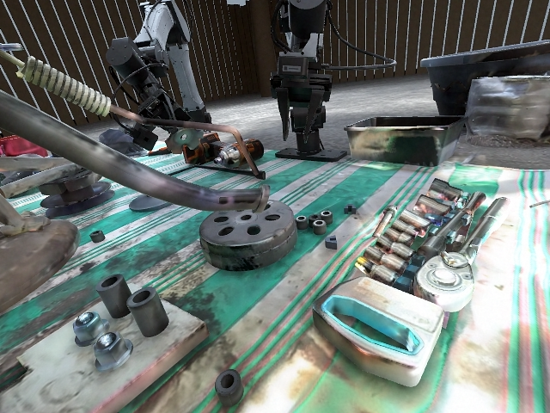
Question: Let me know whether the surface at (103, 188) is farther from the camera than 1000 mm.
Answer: no

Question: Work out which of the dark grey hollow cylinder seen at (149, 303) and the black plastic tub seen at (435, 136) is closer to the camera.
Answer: dark grey hollow cylinder

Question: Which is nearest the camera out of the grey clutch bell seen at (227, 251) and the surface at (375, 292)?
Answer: surface at (375, 292)

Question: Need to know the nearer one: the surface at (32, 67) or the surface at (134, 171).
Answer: surface at (32, 67)

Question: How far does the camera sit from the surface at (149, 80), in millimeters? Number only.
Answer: 594

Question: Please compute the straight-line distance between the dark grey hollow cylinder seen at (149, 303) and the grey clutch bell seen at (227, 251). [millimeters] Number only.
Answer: 109

